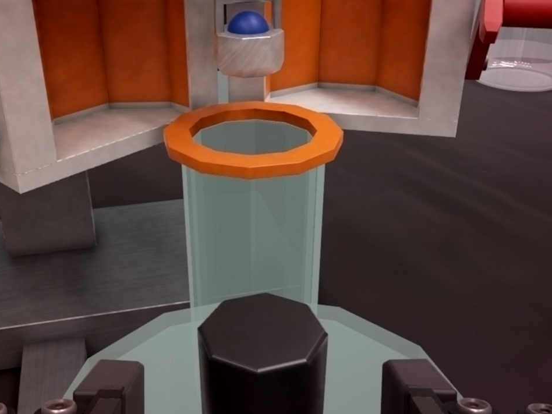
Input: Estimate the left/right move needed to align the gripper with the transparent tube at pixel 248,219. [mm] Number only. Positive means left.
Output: 3
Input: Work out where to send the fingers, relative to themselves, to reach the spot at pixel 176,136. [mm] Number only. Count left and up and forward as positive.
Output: [26, 51, 84]
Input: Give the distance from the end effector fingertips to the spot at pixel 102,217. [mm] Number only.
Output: 229
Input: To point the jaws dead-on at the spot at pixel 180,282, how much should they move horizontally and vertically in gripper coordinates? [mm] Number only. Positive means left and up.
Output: [34, -11]
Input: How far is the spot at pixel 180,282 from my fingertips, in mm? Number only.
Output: 162
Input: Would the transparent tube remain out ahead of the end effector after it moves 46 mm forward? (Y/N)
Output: Y
